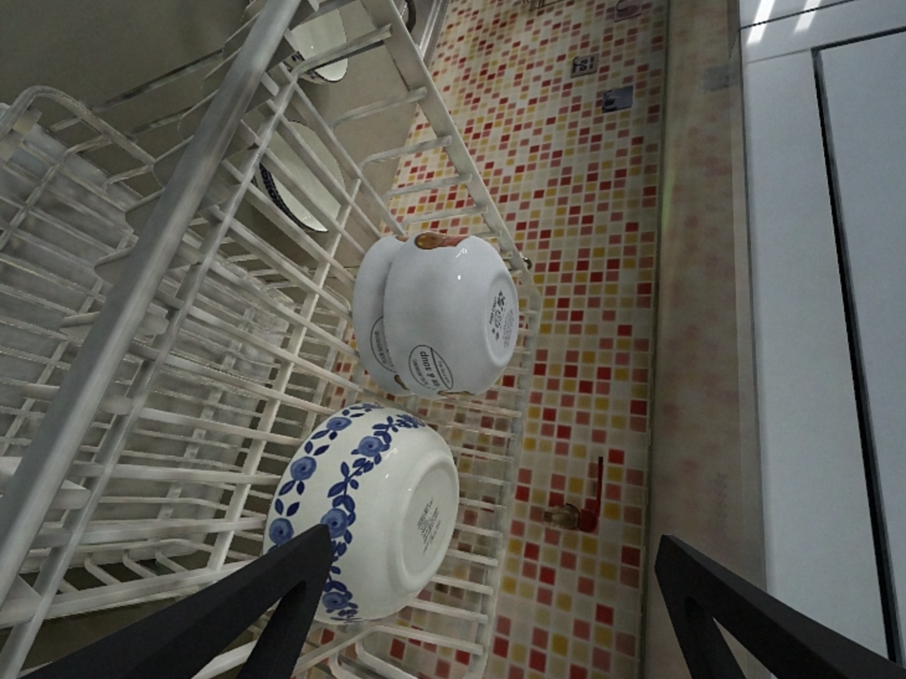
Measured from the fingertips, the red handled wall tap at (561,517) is 343 millimetres away.
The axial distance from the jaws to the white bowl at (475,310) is 153 millimetres.
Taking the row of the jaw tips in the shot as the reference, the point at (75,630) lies below it.
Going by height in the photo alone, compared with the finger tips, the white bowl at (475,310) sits higher.
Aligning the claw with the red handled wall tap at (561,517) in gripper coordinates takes 88 millimetres right and 214 millimetres down.
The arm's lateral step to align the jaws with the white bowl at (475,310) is 12 millimetres left.
